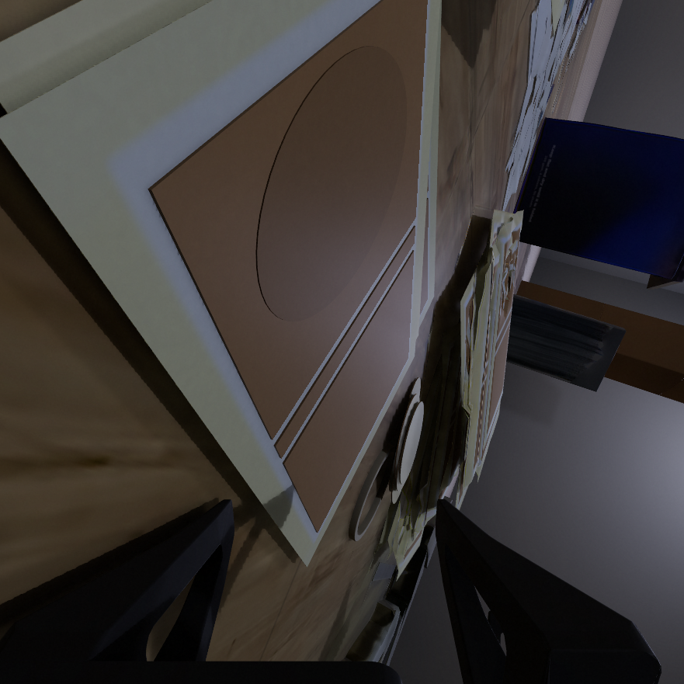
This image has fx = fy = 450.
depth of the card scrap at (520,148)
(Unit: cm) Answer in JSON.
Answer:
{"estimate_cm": 54.9}
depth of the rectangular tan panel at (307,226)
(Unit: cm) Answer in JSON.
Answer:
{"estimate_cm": 12.8}
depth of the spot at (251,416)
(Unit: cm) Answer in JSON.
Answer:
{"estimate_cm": 14.0}
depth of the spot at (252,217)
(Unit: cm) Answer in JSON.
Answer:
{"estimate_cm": 10.5}
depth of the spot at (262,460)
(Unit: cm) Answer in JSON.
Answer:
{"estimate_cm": 15.9}
